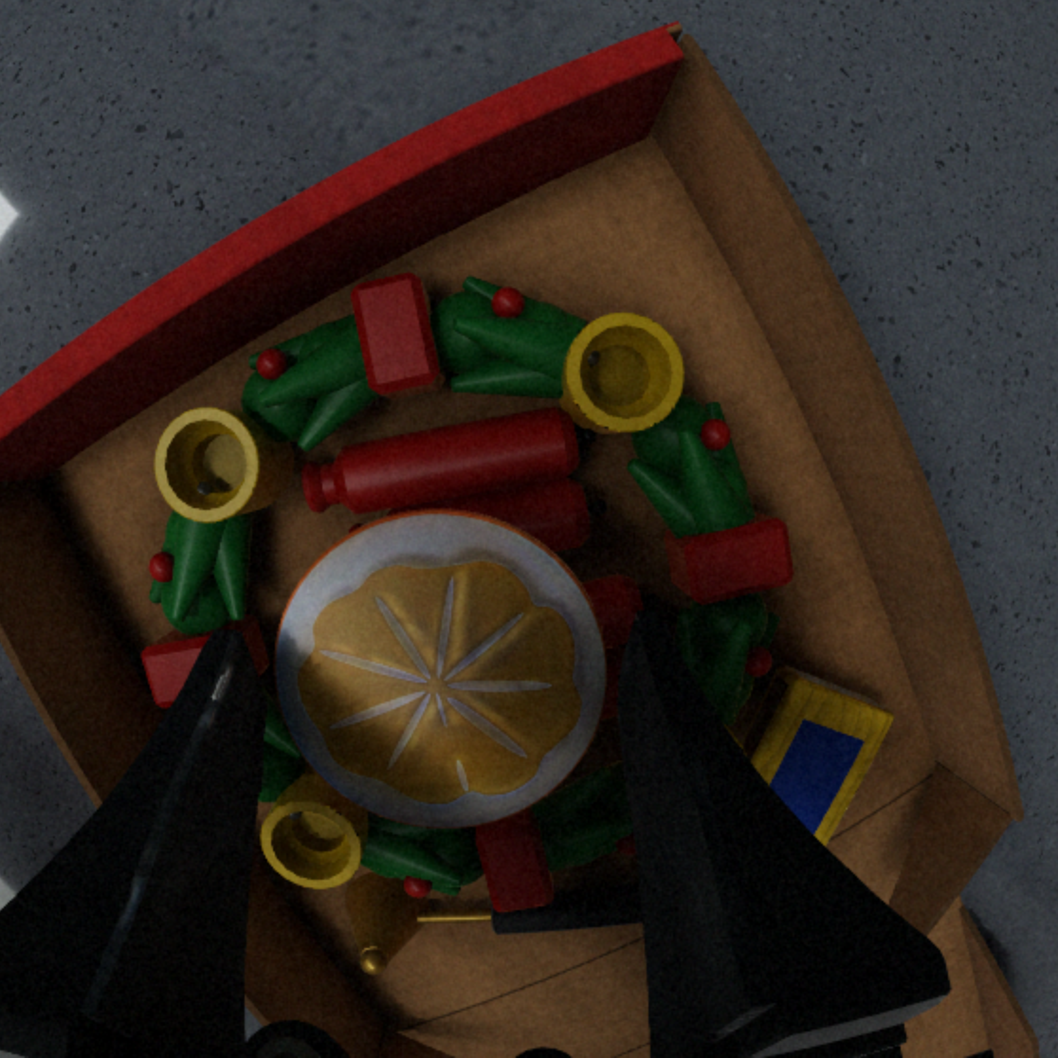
The real-world width of the candle at (364, 473) is close to 1.5 cm.
Physically, the candle at (364, 473) is about 6.5 cm in length.
The image puts the wreath at (620, 357) at a depth of 15.9 cm.
